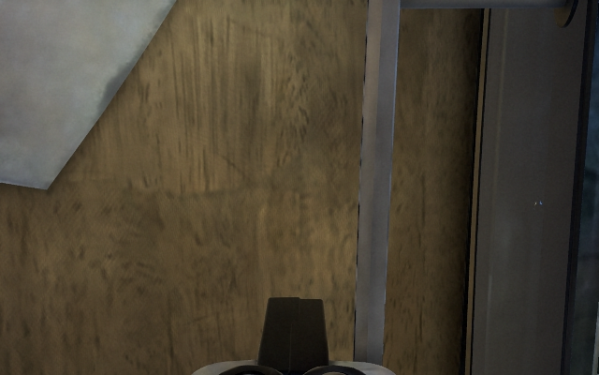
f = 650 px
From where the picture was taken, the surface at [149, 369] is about 282mm away.
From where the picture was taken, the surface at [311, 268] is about 300mm away.
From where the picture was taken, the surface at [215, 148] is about 276mm away.
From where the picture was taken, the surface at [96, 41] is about 251mm away.
